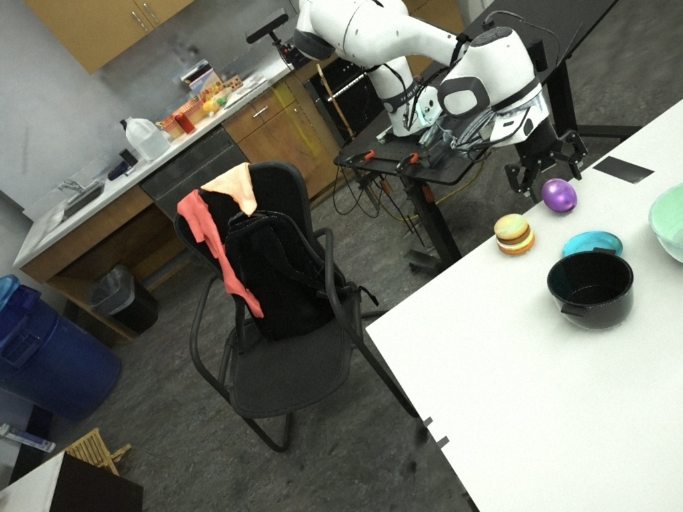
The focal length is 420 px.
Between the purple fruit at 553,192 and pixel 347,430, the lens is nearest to the purple fruit at 553,192.
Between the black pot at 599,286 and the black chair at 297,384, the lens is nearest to the black pot.
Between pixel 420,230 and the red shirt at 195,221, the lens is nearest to the red shirt at 195,221.
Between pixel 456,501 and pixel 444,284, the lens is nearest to pixel 444,284.
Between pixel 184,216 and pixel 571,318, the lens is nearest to pixel 571,318.
